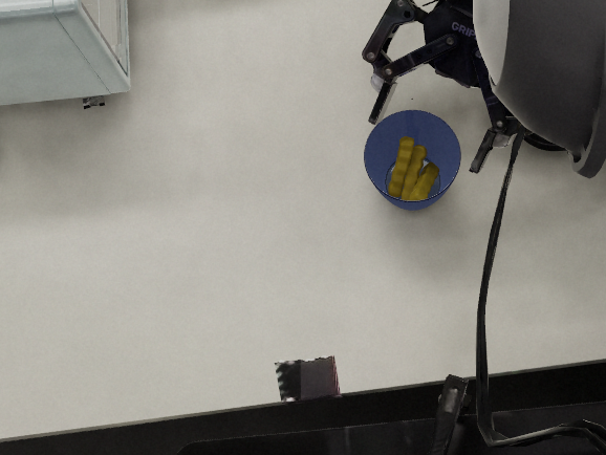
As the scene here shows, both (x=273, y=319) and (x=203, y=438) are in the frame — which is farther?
(x=203, y=438)

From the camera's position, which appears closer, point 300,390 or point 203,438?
point 300,390

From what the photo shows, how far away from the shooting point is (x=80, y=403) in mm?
1004

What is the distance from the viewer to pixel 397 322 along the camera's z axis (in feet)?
3.27

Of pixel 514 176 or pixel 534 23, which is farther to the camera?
pixel 514 176

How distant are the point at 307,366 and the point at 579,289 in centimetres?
23.6

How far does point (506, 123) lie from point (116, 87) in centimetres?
33.6

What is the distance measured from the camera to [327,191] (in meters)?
1.03

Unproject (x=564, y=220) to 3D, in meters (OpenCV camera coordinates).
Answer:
(0.222, -0.006, 1.003)

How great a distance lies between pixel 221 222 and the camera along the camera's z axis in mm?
1031

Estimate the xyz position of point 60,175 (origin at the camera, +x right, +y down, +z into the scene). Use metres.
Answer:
(-0.216, -0.046, 1.055)

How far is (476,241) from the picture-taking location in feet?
3.30

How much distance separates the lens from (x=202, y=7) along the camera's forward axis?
1.08m

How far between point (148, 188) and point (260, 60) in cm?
15.3

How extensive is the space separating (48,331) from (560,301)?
0.44 metres

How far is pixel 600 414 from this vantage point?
93.4 centimetres

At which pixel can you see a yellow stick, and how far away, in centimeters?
(402, 165), 99.7 centimeters

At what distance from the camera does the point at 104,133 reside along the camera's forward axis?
41.77 inches
